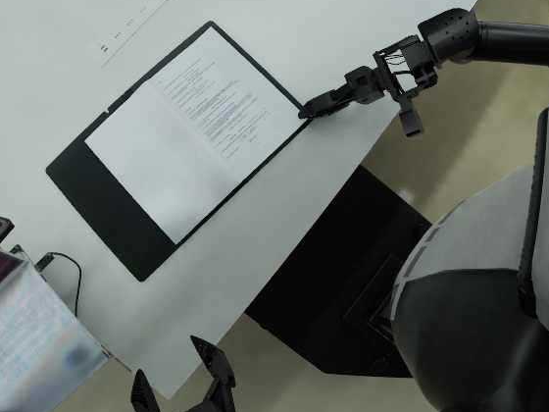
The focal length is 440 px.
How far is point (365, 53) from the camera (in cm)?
95.1
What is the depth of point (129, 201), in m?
0.873
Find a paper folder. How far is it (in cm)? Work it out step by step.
Pixel: (165, 162)
Edge pixels: (91, 227), (260, 65)
Span in pixels = sqrt((260 - 91)**2 + (227 - 65)**2) = 234 px
Physical span ~ 49.0 cm
Distance from the camera = focal length * physical span / span in pixels = 440 * 49.0 / 234 = 92.1 cm
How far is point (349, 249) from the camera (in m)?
1.319
